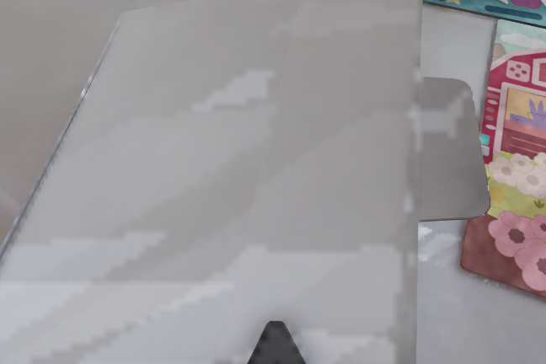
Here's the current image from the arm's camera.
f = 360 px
required lateral move for the spot at (63, 7) - left
fingertips → the spot at (516, 238) - 0.20 m
range to the spot at (63, 7) - 0.34 m
wrist cam up-down from the gripper's centerline to the spot at (63, 7) - up by 0.12 m
